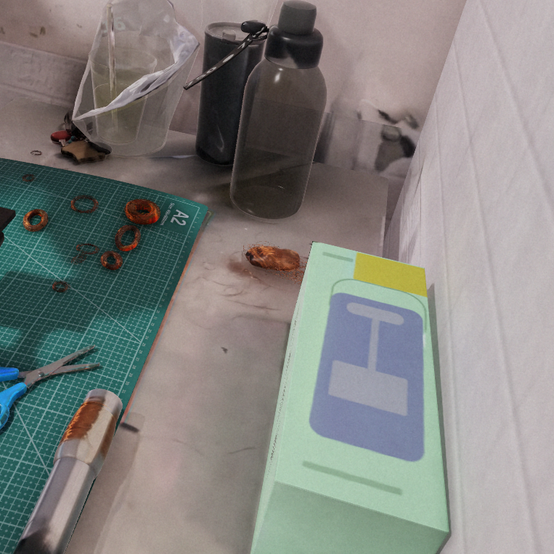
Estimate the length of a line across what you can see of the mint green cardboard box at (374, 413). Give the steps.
Physical span: about 12.4 cm
Opposite edges: (278, 396), (439, 425)
Apparent span = sqrt((439 - 278)^2 + (425 - 396)^2) = 164 px
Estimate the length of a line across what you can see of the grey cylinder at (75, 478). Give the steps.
Physical span: about 3.2 cm
Opposite edges: (52, 468), (91, 485)
Apparent span = sqrt((91 - 52)^2 + (485 - 468)^2) = 43 px
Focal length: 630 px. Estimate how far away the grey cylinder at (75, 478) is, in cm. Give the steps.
Distance = focal length * physical span / apparent span = 630 * 3.2 / 43 = 46.9 cm
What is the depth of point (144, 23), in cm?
89.1
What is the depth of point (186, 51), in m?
0.835
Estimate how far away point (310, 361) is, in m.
0.473
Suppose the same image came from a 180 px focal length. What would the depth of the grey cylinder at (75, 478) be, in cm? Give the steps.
Distance = focal length * physical span / apparent span = 180 * 3.2 / 43 = 13.4 cm
